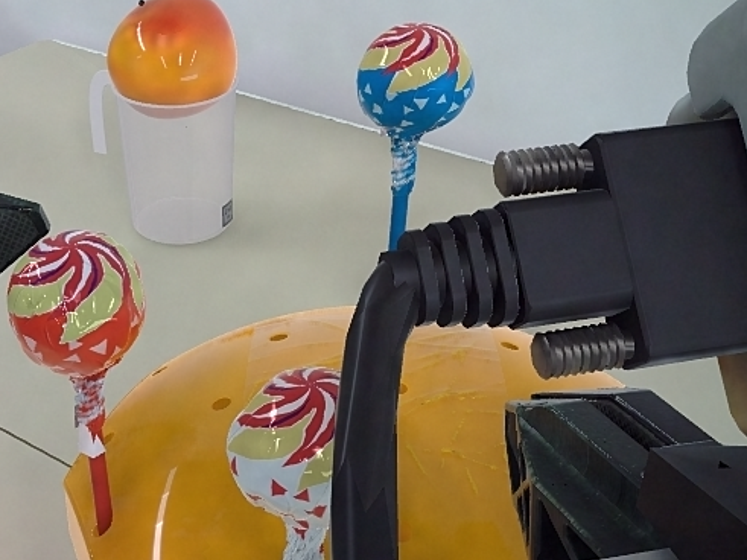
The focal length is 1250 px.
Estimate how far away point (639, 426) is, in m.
0.198
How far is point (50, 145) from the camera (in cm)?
91.5
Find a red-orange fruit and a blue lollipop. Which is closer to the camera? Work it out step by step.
Red-orange fruit: pixel (155, 66), depth ≈ 71.6 cm
Blue lollipop: pixel (406, 72), depth ≈ 26.0 cm
Comparison: 26.0 < 71.6
Closer to the camera: blue lollipop
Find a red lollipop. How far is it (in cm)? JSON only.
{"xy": [67, 323], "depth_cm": 22.2}
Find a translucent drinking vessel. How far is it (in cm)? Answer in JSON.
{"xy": [162, 174], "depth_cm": 75.4}
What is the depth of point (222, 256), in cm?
77.0
